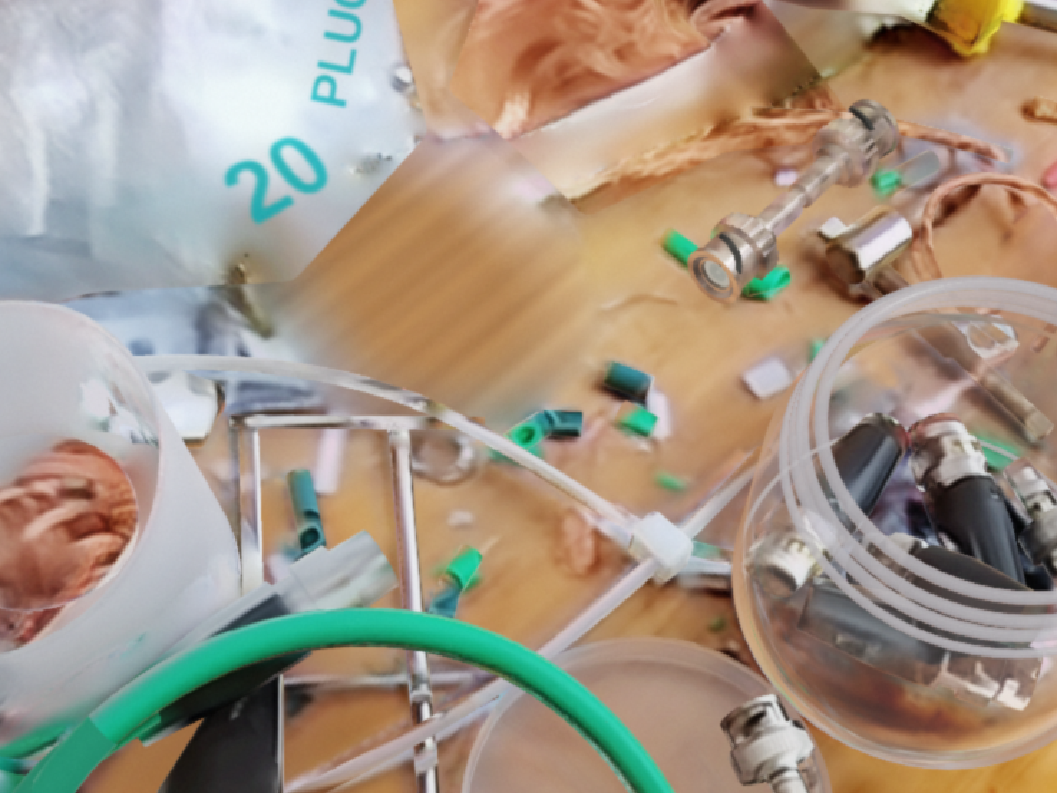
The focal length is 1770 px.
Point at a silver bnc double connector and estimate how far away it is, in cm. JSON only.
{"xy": [747, 237], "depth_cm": 35.4}
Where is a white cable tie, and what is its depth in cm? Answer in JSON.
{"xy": [187, 397], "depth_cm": 34.6}
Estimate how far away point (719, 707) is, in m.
0.322
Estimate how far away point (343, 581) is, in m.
0.296
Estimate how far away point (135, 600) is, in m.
0.291
